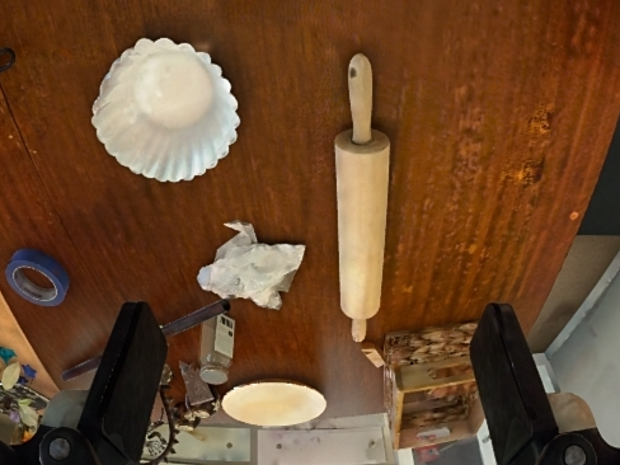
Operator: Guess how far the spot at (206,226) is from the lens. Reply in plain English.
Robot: Roughly 53.4 centimetres from the viewpoint.
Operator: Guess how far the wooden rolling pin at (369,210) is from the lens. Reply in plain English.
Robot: Roughly 45.3 centimetres from the viewpoint.
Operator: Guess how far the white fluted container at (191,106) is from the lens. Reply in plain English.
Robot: Roughly 42.2 centimetres from the viewpoint.
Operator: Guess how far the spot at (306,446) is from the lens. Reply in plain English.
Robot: Roughly 184.1 centimetres from the viewpoint.
